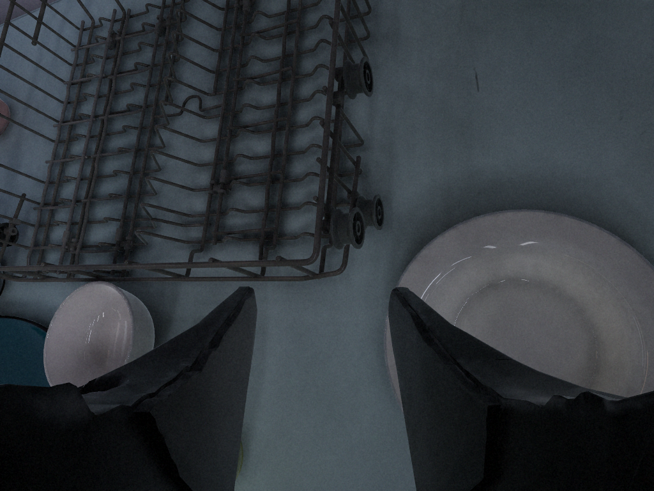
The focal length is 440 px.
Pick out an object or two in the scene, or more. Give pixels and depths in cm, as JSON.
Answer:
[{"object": "grey wire dish rack", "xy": [343, 236], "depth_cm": 30.0}]

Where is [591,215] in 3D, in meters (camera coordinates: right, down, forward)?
(0.195, -0.022, 0.326)

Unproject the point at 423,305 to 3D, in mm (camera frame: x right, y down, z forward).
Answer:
(27, 17, 124)

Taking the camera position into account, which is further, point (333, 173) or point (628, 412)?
point (333, 173)

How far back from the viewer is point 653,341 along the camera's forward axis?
264mm

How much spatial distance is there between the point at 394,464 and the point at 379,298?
0.13 meters

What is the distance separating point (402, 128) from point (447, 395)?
0.35m

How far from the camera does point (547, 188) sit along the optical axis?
343mm

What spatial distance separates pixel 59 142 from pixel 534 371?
0.66 meters

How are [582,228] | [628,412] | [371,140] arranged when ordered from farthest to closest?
[371,140], [582,228], [628,412]

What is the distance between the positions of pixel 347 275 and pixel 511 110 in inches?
7.69

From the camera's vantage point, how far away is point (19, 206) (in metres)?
0.54

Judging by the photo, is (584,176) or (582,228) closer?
(582,228)

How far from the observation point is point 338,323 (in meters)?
0.38

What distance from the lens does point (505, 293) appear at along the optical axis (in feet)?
1.07

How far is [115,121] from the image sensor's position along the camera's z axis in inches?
22.11

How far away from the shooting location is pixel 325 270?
1.298ft

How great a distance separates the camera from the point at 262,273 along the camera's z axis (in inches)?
15.44
